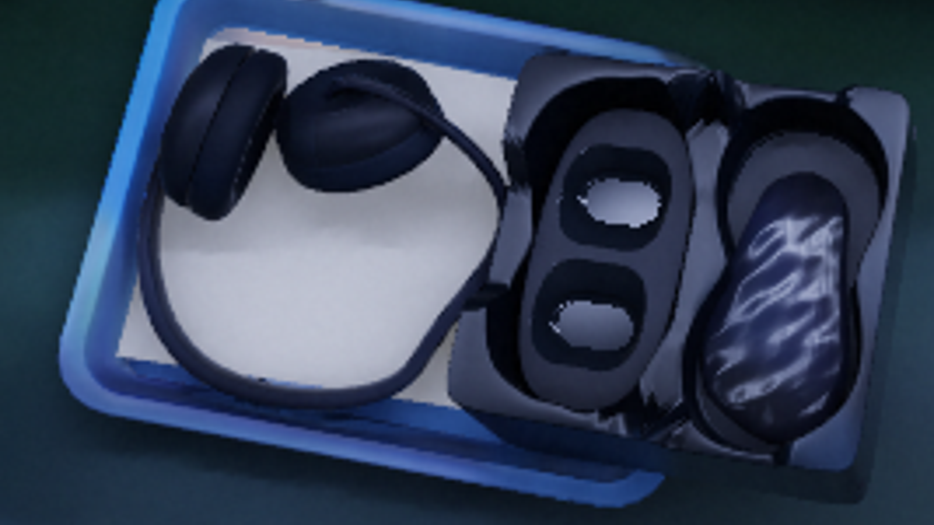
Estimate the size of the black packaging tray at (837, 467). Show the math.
True size ≈ 20.7 cm
Opposite edges: (651, 472), (718, 70)
Size in pixels = √((718 − 651)² + (472 − 70)²) = 408 px
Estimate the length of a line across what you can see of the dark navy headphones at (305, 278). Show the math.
True size ≈ 18.8 cm
Opposite edges: (277, 405), (356, 60)
Size in pixels = √((356 − 277)² + (405 − 60)²) = 354 px
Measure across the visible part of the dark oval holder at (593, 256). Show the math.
True size ≈ 8.3 cm
Opposite edges: (532, 245), (681, 274)
Size in pixels = √((681 − 532)² + (274 − 245)²) = 152 px
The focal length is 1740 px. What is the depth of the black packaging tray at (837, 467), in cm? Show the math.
Distance = focal length × true size ÷ size in pixels = 1740 × 20.7 ÷ 408 = 88.3 cm
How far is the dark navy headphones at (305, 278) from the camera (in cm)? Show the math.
Distance = focal length × true size ÷ size in pixels = 1740 × 18.8 ÷ 354 = 92.4 cm
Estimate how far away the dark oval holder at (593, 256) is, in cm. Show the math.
Distance = focal length × true size ÷ size in pixels = 1740 × 8.3 ÷ 152 = 95.0 cm
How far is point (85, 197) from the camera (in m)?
0.972
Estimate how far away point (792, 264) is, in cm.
88.7
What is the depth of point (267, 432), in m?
0.905
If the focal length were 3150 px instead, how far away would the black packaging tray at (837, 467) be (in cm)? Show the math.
Distance = focal length × true size ÷ size in pixels = 3150 × 20.7 ÷ 408 = 159.8 cm
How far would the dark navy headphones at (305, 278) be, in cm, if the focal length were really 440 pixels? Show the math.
Distance = focal length × true size ÷ size in pixels = 440 × 18.8 ÷ 354 = 23.4 cm
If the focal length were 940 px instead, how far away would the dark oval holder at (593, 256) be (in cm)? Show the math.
Distance = focal length × true size ÷ size in pixels = 940 × 8.3 ÷ 152 = 51.3 cm
